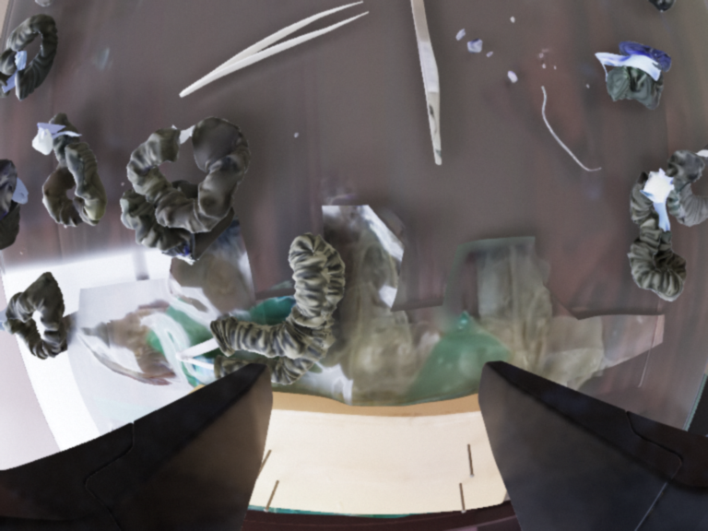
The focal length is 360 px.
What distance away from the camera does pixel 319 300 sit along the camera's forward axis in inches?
6.11

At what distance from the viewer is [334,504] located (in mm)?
177

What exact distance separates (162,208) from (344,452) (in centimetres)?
14.7

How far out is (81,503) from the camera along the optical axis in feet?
0.070

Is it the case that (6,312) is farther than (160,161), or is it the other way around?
(6,312)

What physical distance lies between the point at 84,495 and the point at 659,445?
6.5 centimetres

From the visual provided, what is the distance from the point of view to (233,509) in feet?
0.156

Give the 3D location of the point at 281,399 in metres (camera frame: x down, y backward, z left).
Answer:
(0.070, -0.174, 0.038)

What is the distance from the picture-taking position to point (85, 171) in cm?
14.3

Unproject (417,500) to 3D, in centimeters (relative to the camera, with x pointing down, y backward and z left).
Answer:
(13.6, -17.4, -3.7)

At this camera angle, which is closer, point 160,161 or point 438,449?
point 160,161

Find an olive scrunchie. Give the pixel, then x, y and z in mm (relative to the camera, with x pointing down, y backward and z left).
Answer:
(310,324), at (26, -159, 20)

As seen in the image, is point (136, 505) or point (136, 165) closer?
point (136, 505)

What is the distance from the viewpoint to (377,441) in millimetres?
164

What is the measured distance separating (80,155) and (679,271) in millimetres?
341

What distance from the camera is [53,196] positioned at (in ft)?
0.479

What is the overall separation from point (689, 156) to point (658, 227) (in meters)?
0.048

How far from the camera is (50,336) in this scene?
0.547 feet
